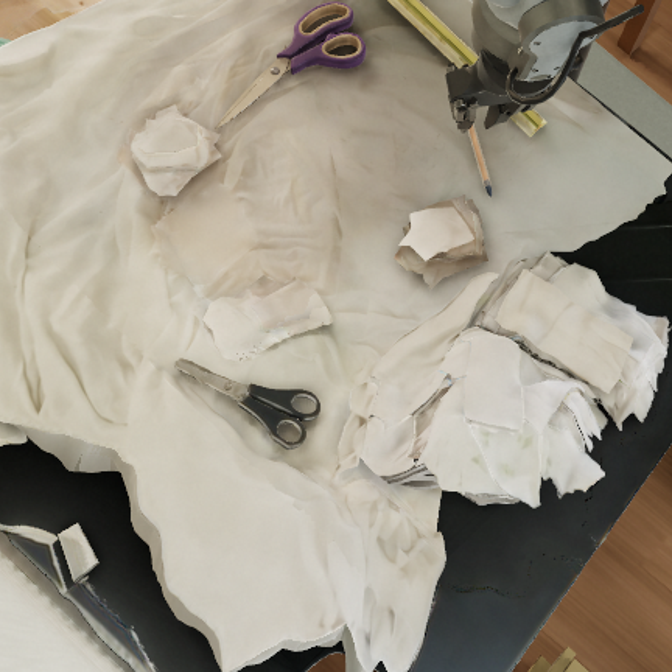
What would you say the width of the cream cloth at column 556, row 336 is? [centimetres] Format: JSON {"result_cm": 5.2}
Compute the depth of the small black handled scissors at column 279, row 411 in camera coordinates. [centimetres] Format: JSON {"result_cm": 77.5}
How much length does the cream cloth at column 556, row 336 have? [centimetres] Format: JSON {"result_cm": 12.2}
